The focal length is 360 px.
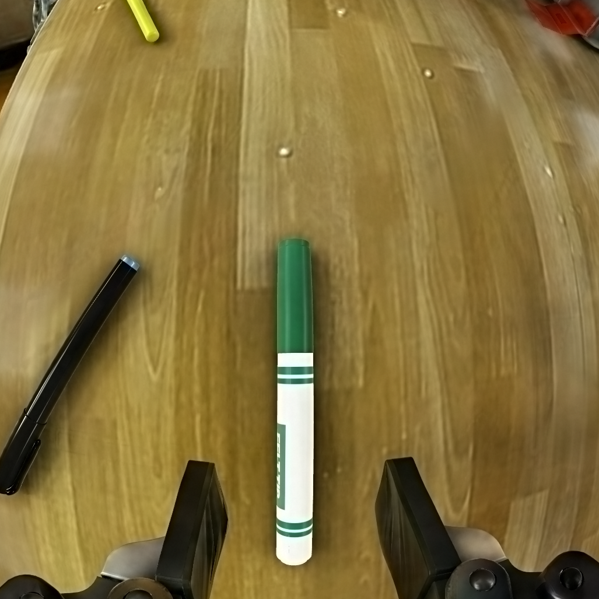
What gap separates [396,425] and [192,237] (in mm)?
124

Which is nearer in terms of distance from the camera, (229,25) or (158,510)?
(158,510)

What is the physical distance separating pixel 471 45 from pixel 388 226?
17.0 centimetres

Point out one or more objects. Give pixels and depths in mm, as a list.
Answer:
- yellow marker (133, 0): 173 mm
- black marker (66, 357): 133 mm

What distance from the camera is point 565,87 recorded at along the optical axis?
0.654 feet

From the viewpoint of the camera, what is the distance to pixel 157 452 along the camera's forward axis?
0.140m

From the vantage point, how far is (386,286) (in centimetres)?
16.0

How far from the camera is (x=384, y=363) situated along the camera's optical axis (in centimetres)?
15.4

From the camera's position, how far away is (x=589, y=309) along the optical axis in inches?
6.59

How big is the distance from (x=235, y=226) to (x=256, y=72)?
97 mm

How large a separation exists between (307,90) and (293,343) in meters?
0.136

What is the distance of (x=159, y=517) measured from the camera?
0.443ft

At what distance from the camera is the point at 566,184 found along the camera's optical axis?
181 millimetres

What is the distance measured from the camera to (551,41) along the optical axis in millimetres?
211

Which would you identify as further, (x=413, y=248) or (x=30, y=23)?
(x=30, y=23)

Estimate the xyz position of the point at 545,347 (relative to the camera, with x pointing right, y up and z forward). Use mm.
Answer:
(130, -27, 161)

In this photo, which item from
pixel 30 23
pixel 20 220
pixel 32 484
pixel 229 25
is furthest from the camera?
pixel 30 23

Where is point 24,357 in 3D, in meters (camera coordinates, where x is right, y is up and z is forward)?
(-0.133, -0.031, 0.141)
